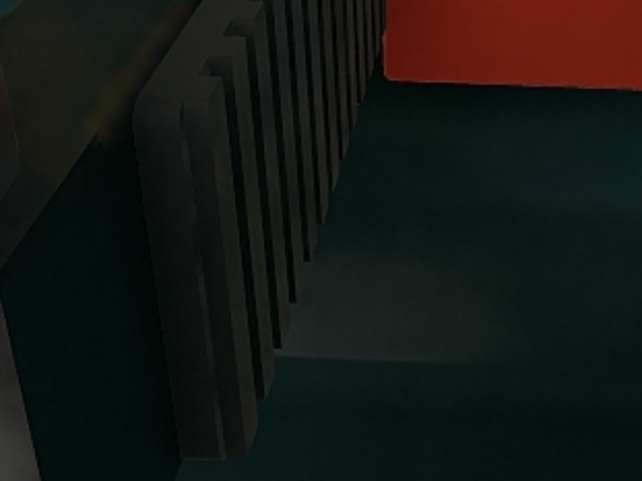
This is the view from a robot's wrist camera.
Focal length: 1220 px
Need depth of the spot at pixel x=550, y=122 from the camera.
1. 452mm
2. 235mm
3. 63mm
4. 122mm
4
Looking at this photo, what's the depth of the spot at pixel x=275, y=166?
1. 117mm
2. 66mm
2
What is the depth value of the spot at pixel x=387, y=285?
1. 268mm
2. 542mm
3. 132mm
4. 65mm
3
